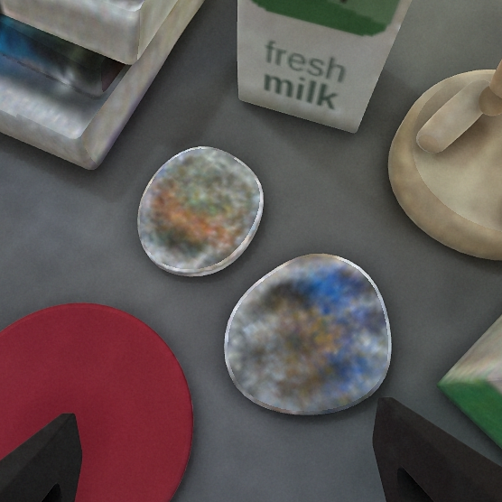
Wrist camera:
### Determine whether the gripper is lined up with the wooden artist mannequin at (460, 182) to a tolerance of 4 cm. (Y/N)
N

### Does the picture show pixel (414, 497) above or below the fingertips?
In the picture, pixel (414, 497) is below the fingertips.

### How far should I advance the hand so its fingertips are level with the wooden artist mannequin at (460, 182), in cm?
Looks like 8.2 cm.

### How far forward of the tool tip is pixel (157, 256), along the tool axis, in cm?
Roughly 8.0 cm.

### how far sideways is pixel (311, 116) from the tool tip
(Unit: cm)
It comes to 3.8 cm right.

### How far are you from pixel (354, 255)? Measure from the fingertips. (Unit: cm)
Approximately 9.7 cm.

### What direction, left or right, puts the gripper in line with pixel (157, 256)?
I'm going with left.

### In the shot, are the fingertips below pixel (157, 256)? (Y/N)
Y.

